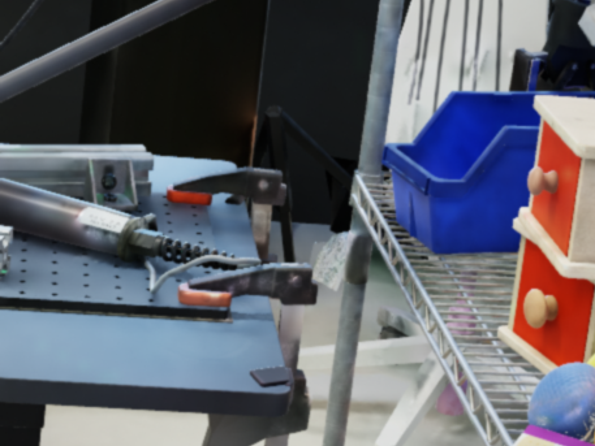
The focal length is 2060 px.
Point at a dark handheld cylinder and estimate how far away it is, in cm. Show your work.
Pixel: (82, 220)
Edges: (101, 250), (111, 209)
Size in the image = sqrt((111 - 101)^2 + (250 - 209)^2) = 42 px
Actual size: about 3.6 cm
Depth = focal length * actual size / size in the image = 2060 * 3.6 / 42 = 176.6 cm
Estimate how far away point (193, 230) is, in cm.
183.6
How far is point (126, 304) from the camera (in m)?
1.637
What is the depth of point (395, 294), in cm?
403.4
